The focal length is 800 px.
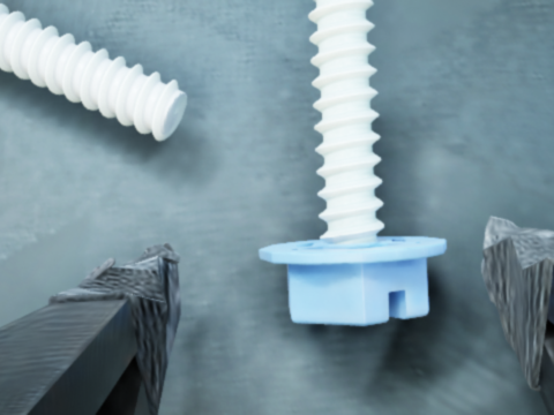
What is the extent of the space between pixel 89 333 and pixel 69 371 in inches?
0.44

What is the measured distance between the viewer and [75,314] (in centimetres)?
11.0

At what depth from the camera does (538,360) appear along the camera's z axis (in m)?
0.125

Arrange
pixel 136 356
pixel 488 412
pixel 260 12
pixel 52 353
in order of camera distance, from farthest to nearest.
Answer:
pixel 260 12, pixel 488 412, pixel 136 356, pixel 52 353

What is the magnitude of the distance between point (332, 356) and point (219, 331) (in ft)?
0.075

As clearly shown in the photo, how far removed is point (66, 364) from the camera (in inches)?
3.58

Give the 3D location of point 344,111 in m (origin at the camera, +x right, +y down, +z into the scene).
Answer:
(0.012, -0.017, 0.140)

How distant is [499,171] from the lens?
165 millimetres

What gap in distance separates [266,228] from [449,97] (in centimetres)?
4.8

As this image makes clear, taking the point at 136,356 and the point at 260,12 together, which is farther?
the point at 260,12

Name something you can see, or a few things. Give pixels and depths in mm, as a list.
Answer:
- screw (352, 277): 132 mm

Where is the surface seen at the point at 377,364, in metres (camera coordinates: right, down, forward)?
(0.020, 0.031, 0.156)

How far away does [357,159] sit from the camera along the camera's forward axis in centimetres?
13.9

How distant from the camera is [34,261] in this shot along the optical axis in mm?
164

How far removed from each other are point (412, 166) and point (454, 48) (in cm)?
2.8

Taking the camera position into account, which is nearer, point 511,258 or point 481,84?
point 511,258

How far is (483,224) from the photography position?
162 millimetres

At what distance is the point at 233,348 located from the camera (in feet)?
0.518
